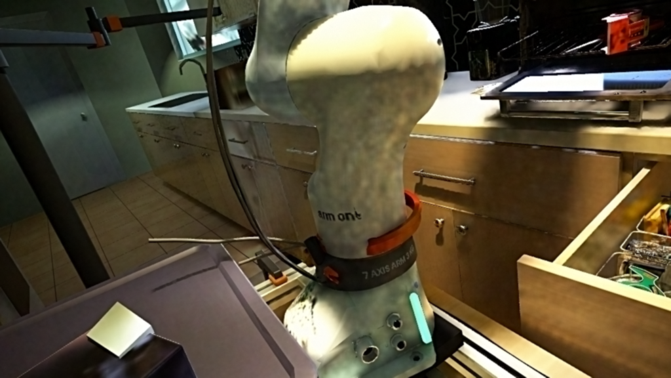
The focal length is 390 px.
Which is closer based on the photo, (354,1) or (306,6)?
(306,6)

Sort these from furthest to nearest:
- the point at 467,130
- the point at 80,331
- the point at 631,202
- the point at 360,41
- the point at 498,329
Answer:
the point at 467,130
the point at 631,202
the point at 498,329
the point at 80,331
the point at 360,41

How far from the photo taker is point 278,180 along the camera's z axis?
1.915 m

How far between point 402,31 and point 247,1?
6.684ft

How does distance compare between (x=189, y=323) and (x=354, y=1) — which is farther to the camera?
(x=354, y=1)

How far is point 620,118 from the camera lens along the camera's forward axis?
0.703 m

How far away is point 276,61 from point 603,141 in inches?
25.42

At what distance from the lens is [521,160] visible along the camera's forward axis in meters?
0.860

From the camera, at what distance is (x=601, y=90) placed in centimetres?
72.7

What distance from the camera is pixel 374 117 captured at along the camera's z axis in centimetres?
32.5

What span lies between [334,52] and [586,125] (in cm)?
66.6

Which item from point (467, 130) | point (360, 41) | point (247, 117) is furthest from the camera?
point (247, 117)

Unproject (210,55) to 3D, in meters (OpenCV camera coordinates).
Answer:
(-0.129, -0.138, 0.401)

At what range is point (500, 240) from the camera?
1001 millimetres

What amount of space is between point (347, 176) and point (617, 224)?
1.680 ft

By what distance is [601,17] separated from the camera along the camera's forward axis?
104.8 centimetres

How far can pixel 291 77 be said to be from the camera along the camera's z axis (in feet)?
1.214

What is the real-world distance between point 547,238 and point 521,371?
1.775 ft

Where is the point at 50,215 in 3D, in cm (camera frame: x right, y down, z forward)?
(-43.0, 4.0, 58.6)

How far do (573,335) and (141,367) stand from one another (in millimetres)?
493

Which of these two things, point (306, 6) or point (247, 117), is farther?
point (247, 117)

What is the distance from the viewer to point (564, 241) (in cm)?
86.3

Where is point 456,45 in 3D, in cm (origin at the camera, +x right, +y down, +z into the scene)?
(49.5, -58.6, 158.7)
